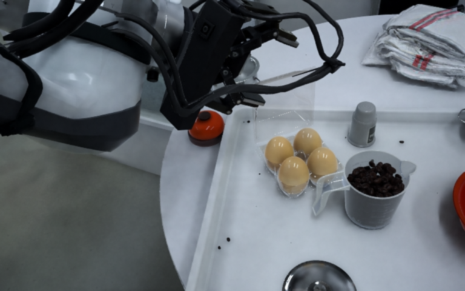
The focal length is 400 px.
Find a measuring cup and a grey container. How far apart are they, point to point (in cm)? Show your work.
Measuring cup: pixel (382, 213), depth ≈ 51.0 cm
Grey container: pixel (362, 112), depth ≈ 61.9 cm
Gap across the image ≈ 14.0 cm
Depth gap = 61.9 - 51.0 = 10.9 cm
Distance = sqrt(gap across the image^2 + depth gap^2) = sqrt(14.0^2 + 10.9^2) = 17.7 cm
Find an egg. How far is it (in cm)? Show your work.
Location: (283, 150)
Edge pixels: (266, 157), (289, 142)
Span in the image = sqrt((289 - 266)^2 + (157 - 142)^2) = 27 px
Physical span ≈ 4.2 cm
Distance from the camera = focal length * physical span / span in the image = 400 * 4.2 / 27 = 62.2 cm
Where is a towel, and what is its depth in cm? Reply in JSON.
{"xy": [417, 18], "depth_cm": 78.8}
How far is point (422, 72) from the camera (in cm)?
74.9
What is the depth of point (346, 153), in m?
0.653
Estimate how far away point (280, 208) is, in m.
0.589
